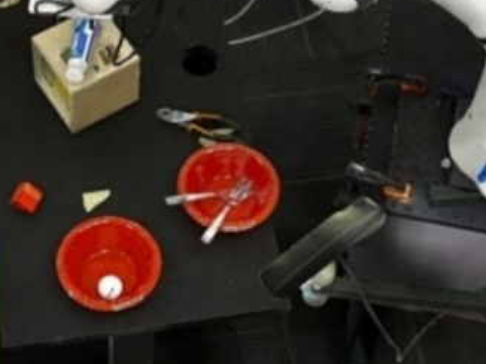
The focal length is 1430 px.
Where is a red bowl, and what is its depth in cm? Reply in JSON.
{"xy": [105, 240], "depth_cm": 246.4}
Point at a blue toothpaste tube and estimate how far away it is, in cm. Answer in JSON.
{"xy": [81, 32], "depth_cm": 251.3}
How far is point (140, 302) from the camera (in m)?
2.423
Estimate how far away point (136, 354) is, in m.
2.798
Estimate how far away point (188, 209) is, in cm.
246.5
